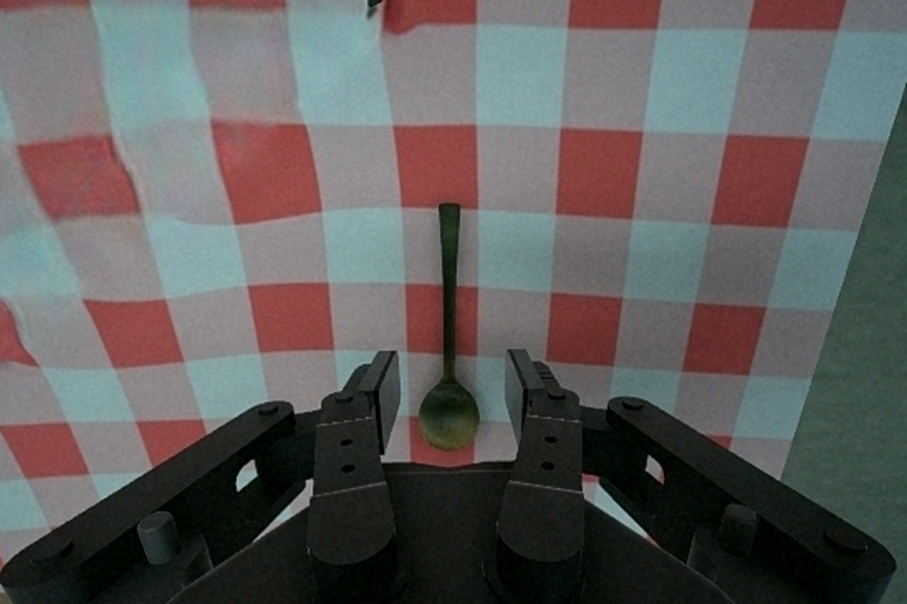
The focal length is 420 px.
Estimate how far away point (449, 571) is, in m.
0.06
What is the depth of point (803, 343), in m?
0.23
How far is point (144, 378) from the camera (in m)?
0.24
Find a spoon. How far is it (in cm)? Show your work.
Pixel: (454, 409)
Opposite edges: (449, 201), (449, 451)
Size in pixels = 451 - 201 = 250 px
Actual size ≈ 13.8 cm
Depth = focal length * actual size / size in pixels = 420 * 13.8 / 250 = 23.2 cm
